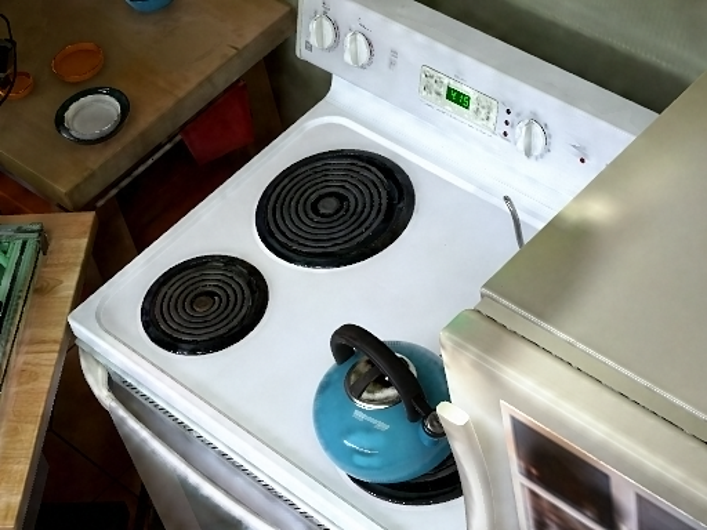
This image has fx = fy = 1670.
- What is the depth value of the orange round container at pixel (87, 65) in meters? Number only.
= 2.87
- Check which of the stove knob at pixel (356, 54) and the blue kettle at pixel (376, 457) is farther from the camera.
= stove knob
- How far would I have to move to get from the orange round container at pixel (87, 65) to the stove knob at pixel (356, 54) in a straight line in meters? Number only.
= 0.59
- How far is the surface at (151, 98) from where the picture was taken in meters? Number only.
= 2.79
